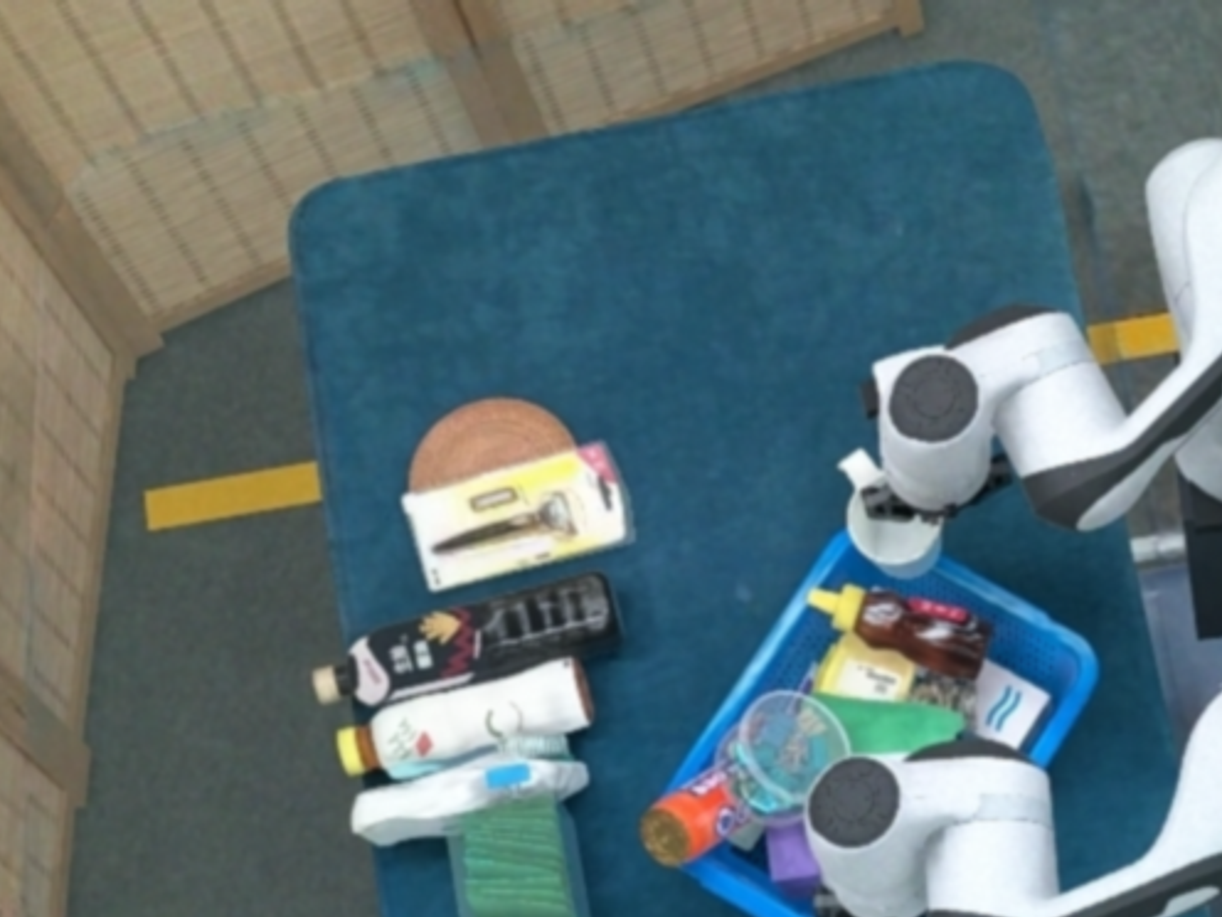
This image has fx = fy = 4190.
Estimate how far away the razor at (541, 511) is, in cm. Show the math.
Real size ≈ 20.1 cm
Opposite edges: (414, 546), (627, 488)
Size in the image = √((627 - 414)² + (546 - 488)²) = 221 px
Distance from the camera = focal length · real size / size in the image = 4190 · 20.1 / 221 = 381.1 cm
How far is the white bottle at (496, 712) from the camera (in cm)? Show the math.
Real size ≈ 21.2 cm
Opposite edges: (357, 747), (588, 689)
Size in the image = √((588 - 357)² + (747 - 689)²) = 238 px
Distance from the camera = focal length · real size / size in the image = 4190 · 21.2 / 238 = 373.2 cm
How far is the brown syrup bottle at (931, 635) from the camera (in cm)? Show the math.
Real size ≈ 11.4 cm
Opposite edges: (860, 611), (985, 653)
Size in the image = √((985 - 860)² + (653 - 611)²) = 132 px
Distance from the camera = focal length · real size / size in the image = 4190 · 11.4 / 132 = 361.9 cm
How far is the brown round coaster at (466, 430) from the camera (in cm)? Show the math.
Real size ≈ 13.2 cm
Opposite edges: (414, 454), (553, 416)
Size in the image = √((553 - 414)² + (454 - 416)²) = 144 px
Distance from the camera = focal length · real size / size in the image = 4190 · 13.2 / 144 = 384.1 cm
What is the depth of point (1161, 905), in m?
2.98
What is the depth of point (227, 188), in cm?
455.0
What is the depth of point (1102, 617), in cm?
372.4
